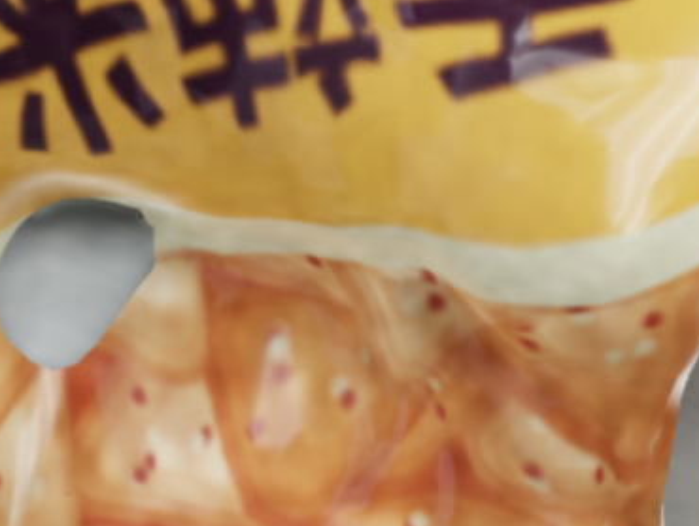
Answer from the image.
The distance separating the surface at x=484, y=80 and the surface at x=238, y=157 is roughly 0.8 inches.
The z-distance from the camera to the surface at x=138, y=521 is 5.2 inches.
The estimated depth of the surface at x=484, y=80 from the camera is 3.7 inches.
Between the surface at x=569, y=95 and the surface at x=210, y=475, the greater distance from the camera belongs to the surface at x=210, y=475.
